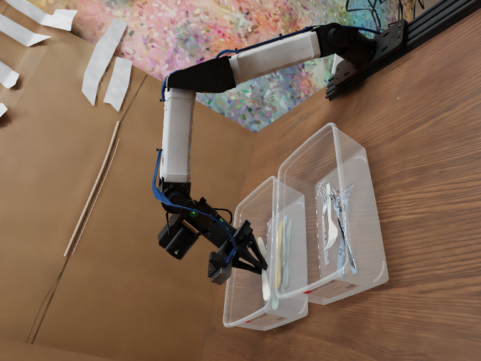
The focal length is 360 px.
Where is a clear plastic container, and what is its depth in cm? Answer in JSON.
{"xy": [366, 242], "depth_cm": 56.3}
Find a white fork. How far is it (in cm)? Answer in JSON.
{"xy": [333, 232], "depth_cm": 71.3}
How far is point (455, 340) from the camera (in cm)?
44.0
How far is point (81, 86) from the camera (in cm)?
104.3
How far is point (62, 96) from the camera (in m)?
1.012
